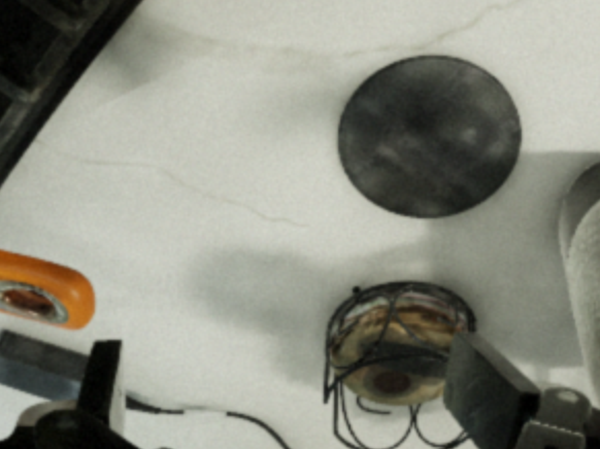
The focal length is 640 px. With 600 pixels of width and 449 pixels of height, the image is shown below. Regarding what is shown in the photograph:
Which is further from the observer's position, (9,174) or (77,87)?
(9,174)

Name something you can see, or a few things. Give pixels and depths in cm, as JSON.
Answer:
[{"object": "flat black disc", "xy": [413, 165], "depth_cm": 38.5}]

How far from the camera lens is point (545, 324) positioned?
1.551ft

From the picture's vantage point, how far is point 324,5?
1.087 ft

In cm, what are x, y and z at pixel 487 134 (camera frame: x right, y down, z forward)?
(11.2, -5.3, 36.8)

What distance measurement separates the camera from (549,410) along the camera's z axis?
0.388 ft

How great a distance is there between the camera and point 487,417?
0.143 m

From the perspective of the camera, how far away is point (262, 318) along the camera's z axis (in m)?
0.489

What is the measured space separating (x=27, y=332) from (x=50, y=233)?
0.433ft

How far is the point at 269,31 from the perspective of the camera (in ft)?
1.125

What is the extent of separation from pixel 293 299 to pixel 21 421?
36.7 cm

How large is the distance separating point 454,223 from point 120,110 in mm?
227

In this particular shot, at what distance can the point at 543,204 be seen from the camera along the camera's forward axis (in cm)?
40.3

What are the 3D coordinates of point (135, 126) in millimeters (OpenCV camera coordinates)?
(-102, -62, 386)

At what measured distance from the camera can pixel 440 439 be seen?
58.1 centimetres

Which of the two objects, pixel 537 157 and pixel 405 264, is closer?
pixel 537 157

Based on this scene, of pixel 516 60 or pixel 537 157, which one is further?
pixel 537 157

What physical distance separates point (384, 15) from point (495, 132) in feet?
0.316
